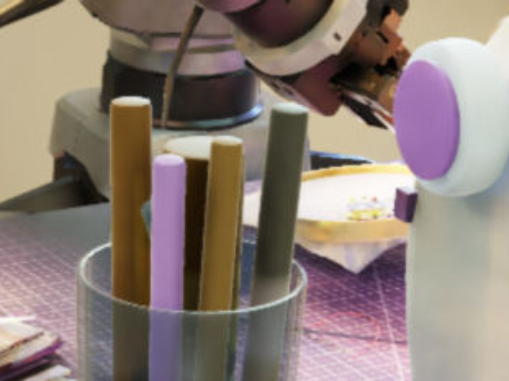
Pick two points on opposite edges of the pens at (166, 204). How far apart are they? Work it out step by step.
Real size ≈ 3.9 cm
Edges: (111, 204), (243, 204)
Size in the image = 243 - 111 = 132 px
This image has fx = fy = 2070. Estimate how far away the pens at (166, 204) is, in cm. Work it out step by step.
Depth = focal length · real size / size in the image = 2070 · 3.9 / 132 = 61.2 cm
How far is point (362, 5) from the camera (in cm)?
84.4
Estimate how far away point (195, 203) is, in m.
0.579
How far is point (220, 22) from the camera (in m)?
1.108
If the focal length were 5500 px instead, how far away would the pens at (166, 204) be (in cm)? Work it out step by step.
Depth = focal length · real size / size in the image = 5500 · 3.9 / 132 = 162.5 cm
